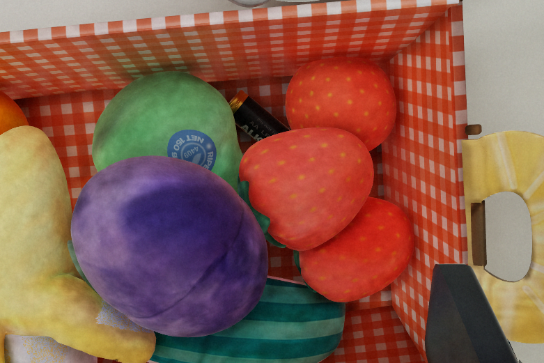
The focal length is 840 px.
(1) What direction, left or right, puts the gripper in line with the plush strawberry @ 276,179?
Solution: The answer is right.
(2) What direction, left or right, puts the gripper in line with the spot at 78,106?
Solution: The answer is left.
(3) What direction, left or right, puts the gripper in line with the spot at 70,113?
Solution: The answer is left.
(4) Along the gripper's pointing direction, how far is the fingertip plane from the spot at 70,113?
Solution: 24.2 centimeters more.
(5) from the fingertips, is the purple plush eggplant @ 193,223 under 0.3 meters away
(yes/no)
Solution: Yes
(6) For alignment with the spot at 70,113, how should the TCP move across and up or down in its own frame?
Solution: To line the gripper up with the spot at 70,113 in its own frame, it should move 7.0 centimeters left and 5.7 centimeters down.
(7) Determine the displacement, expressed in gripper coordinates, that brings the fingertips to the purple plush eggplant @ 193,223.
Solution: Measured from the fingertips in the gripper's own frame, the purple plush eggplant @ 193,223 lies 0.6 centimeters left, 5.3 centimeters down and 12.0 centimeters forward.
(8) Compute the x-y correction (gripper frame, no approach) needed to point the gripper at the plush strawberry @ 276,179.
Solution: It's 2.5 centimeters right and 5.0 centimeters down in the gripper's frame.
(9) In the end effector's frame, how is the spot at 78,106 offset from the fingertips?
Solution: Measured from the fingertips in the gripper frame, the spot at 78,106 lies 6.7 centimeters left, 5.4 centimeters down and 24.2 centimeters forward.
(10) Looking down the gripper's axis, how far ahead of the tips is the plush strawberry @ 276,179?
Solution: Close to 15.1 centimeters.
